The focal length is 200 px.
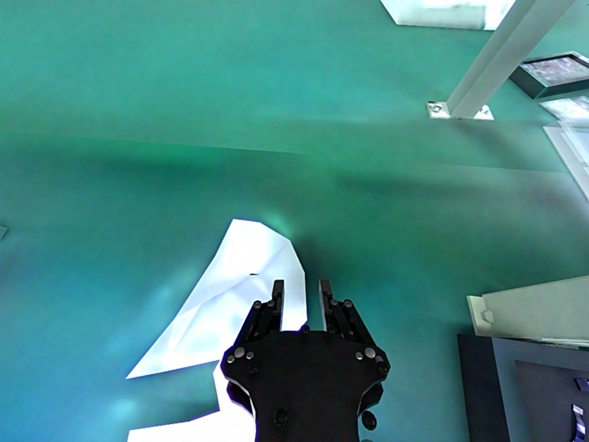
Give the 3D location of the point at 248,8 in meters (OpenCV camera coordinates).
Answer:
(-0.116, -0.540, 0.512)

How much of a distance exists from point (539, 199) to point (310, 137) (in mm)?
304

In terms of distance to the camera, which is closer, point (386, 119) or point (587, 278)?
point (587, 278)

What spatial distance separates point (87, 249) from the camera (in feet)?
0.773

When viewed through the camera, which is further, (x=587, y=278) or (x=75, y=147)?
(x=75, y=147)

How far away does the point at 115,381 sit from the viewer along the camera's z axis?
18.0 cm

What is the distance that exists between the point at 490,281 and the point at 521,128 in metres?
0.265

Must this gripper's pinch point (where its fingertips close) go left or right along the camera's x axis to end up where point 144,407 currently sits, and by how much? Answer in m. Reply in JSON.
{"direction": "left", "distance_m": 0.134}

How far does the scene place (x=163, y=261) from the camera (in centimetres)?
22.7

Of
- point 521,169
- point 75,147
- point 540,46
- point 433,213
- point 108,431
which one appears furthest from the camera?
point 540,46

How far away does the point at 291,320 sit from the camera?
0.629 feet

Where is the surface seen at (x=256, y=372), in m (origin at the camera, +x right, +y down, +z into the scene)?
(-0.019, 0.078, 0.103)

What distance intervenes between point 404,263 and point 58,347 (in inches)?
13.97

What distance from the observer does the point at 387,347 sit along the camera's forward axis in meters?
0.186

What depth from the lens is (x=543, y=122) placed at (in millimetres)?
309

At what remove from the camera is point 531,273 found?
0.212 m

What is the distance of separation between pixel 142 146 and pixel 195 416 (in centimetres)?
34.4

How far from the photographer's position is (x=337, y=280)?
213mm

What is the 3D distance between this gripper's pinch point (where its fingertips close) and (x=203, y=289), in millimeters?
104

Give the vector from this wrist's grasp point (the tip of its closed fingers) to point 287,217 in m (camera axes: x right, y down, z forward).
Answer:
(-0.015, -0.062, 0.070)

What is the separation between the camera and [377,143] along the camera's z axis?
298 millimetres

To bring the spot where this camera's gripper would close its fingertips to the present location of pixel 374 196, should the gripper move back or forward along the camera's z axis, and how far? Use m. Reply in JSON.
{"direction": "forward", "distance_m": 0.080}

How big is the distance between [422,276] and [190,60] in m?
0.555

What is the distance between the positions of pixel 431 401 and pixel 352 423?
0.458 ft

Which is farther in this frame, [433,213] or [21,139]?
[21,139]

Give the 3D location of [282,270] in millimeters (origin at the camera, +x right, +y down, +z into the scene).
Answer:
(-13, 52, 213)

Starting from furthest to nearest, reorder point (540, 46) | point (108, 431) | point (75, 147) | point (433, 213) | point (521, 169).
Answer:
point (540, 46) > point (75, 147) > point (521, 169) > point (433, 213) > point (108, 431)
